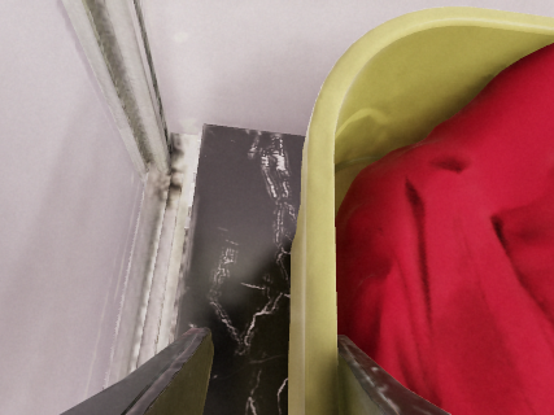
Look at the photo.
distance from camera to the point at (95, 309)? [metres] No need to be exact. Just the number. 0.26
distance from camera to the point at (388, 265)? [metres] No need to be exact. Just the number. 0.12
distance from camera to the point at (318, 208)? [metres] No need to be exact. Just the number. 0.10
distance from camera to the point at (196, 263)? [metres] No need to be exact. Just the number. 0.26
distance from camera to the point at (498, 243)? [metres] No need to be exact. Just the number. 0.12
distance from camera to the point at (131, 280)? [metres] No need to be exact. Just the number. 0.28
